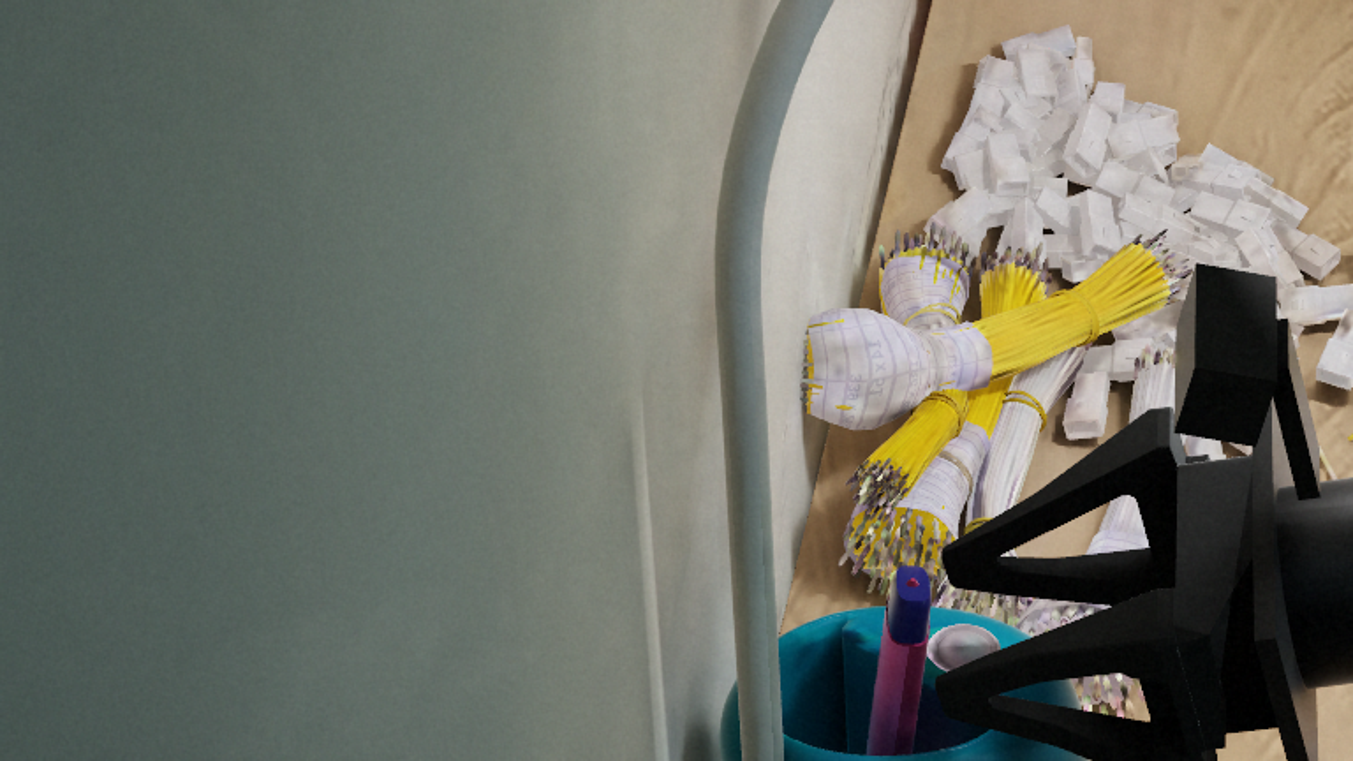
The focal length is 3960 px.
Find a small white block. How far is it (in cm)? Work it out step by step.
Location: (1283, 206)
Opposite edges: (1245, 185), (1301, 220)
Span in the image = sqrt((1301 - 1245)**2 + (220 - 185)**2) = 66 px
Real span ~ 2.4 cm
Depth = focal length * real span / span in the image = 3960 * 2.4 / 66 = 144.0 cm
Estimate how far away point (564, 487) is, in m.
0.936
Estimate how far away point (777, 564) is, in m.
1.320
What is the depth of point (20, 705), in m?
0.551
